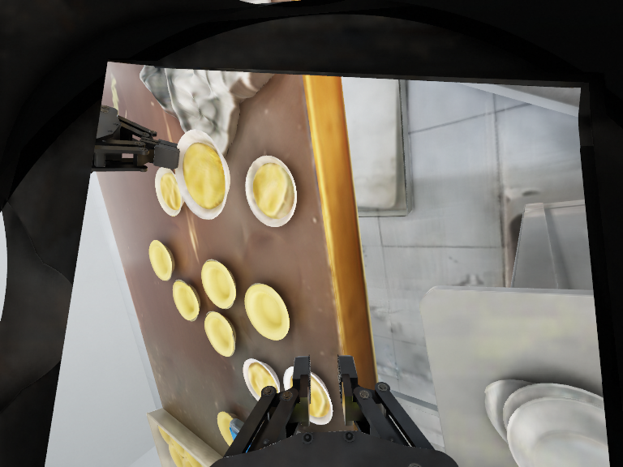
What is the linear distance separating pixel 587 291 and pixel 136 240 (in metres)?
0.67

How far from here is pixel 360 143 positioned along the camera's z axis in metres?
1.10

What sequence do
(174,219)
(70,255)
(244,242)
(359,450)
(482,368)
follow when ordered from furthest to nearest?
(174,219)
(244,242)
(482,368)
(359,450)
(70,255)

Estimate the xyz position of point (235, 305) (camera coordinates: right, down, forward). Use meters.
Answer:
(-0.112, 0.106, 0.418)

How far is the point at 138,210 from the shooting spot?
547 mm

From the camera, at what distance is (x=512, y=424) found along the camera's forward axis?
19.7 centimetres

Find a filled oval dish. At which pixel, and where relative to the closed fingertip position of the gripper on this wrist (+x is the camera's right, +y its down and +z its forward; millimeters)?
[209, 197], offset (-95, -107, 74)

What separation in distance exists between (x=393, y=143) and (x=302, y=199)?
2.772 feet

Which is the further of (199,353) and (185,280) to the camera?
(199,353)

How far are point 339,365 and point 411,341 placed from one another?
1.15 metres

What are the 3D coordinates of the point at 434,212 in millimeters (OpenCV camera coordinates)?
(432, -73, 998)

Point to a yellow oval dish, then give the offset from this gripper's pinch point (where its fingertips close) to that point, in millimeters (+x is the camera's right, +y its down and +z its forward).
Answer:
(272, 316), offset (-57, 31, 199)

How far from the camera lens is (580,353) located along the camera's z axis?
18.7 cm

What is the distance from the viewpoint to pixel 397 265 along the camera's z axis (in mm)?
1129

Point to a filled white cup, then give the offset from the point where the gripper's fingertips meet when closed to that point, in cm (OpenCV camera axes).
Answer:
(272,193), offset (-4.8, -11.9, 13.2)

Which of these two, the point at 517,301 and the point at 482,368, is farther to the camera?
the point at 482,368

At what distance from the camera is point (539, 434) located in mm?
179

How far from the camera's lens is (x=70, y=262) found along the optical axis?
0.01 metres

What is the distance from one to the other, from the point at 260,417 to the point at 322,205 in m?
0.19

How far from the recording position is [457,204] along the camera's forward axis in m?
0.95
